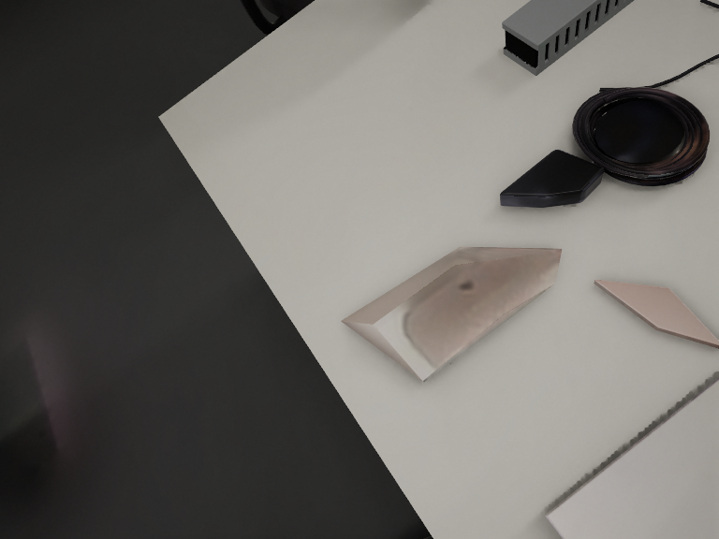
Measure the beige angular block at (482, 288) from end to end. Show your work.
Physical size ≈ 16.4 cm
Edges: (382, 351), (548, 248)
Size in the image = √((548 − 382)² + (351 − 248)²) = 195 px
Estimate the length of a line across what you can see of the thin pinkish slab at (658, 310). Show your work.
Physical size ≈ 3.1 cm
Edges: (649, 324), (673, 291)
Size in the image = √((673 − 649)² + (324 − 291)²) = 41 px
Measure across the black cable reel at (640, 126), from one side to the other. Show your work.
Physical size ≈ 8.9 cm
Edges: (640, 87), (640, 186)
Size in the image = 186 − 87 = 99 px
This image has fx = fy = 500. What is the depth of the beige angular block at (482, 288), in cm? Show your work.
Depth = focal length × physical size ÷ size in the image = 500 × 16.4 ÷ 195 = 42.1 cm
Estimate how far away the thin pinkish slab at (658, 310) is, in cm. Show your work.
Depth = focal length × physical size ÷ size in the image = 500 × 3.1 ÷ 41 = 37.8 cm
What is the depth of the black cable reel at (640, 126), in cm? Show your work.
Depth = focal length × physical size ÷ size in the image = 500 × 8.9 ÷ 99 = 44.9 cm
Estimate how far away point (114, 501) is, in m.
1.250
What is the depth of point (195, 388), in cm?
131.4
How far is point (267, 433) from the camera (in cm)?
120.7
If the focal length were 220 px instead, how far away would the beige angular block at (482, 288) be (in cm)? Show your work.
Depth = focal length × physical size ÷ size in the image = 220 × 16.4 ÷ 195 = 18.5 cm
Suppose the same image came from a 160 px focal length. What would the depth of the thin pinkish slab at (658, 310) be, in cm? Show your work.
Depth = focal length × physical size ÷ size in the image = 160 × 3.1 ÷ 41 = 12.1 cm
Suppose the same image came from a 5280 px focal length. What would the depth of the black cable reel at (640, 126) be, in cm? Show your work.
Depth = focal length × physical size ÷ size in the image = 5280 × 8.9 ÷ 99 = 474.7 cm
